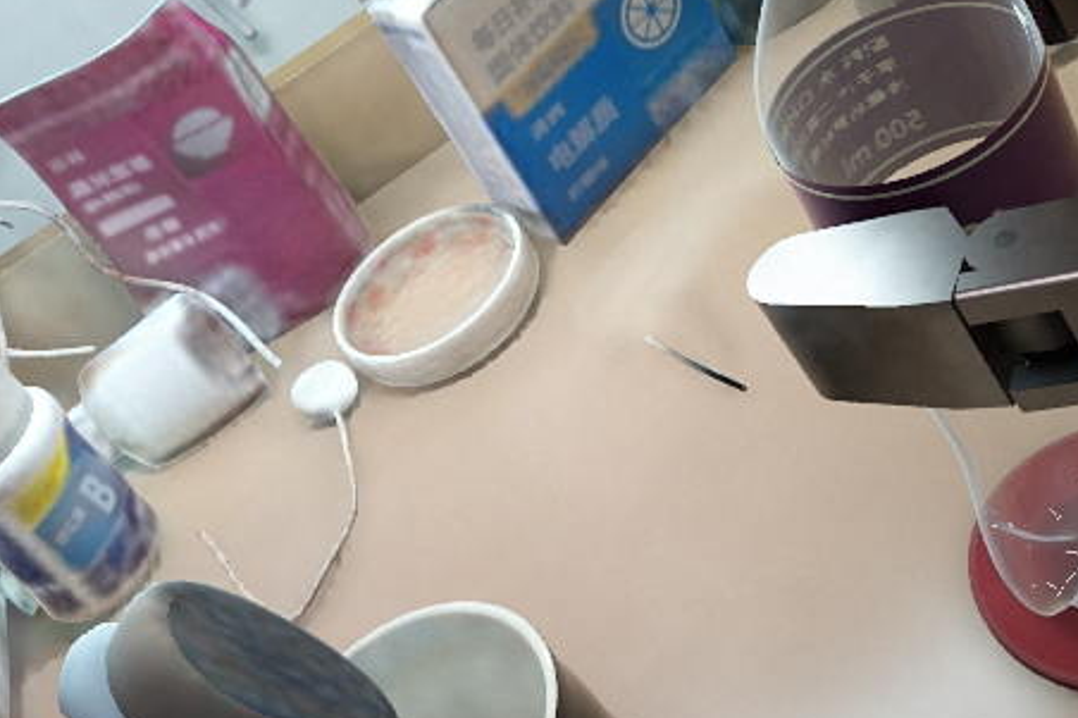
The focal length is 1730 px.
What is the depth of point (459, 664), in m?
0.498
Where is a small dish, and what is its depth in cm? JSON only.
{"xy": [447, 285], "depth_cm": 75.6}
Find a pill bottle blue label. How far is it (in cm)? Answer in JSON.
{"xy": [29, 506], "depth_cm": 68.5}
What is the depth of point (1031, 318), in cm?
34.5
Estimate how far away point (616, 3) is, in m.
0.739
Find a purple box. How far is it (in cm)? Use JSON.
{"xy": [180, 127], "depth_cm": 74.4}
